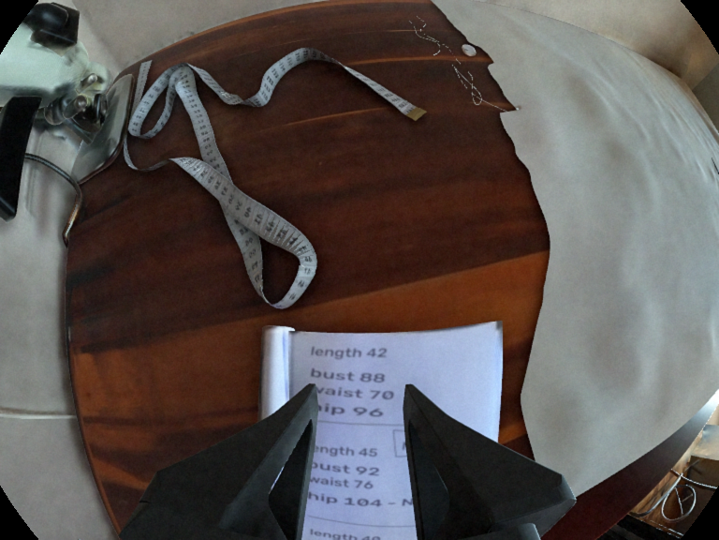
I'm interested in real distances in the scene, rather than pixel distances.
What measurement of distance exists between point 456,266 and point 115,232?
0.988 feet

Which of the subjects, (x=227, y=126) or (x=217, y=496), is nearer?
(x=217, y=496)

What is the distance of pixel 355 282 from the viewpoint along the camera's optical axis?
7.64 inches

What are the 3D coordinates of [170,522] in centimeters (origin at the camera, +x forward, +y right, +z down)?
(2.7, -3.1, 4.1)

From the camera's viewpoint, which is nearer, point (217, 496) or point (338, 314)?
point (217, 496)

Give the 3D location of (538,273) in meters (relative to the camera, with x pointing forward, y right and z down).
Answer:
(0.197, 0.141, 0.003)

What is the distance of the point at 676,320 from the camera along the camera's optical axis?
0.597 ft

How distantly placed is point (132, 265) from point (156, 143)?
131 millimetres

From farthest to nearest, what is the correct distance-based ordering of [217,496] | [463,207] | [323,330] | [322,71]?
[322,71] > [463,207] > [323,330] > [217,496]

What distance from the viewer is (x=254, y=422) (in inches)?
6.67

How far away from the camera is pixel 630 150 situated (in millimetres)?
229

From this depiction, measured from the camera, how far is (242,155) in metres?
0.220

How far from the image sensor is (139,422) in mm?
164

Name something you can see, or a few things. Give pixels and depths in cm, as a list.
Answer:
- white measuring tape [240, 207]: 19.5 cm
- dark power cord [77, 187]: 20.5 cm

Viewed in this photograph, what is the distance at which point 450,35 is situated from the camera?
0.273m

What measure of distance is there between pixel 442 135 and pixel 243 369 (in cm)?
24.4

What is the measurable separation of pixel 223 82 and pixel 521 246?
0.338 meters

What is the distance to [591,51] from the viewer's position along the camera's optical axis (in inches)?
11.71
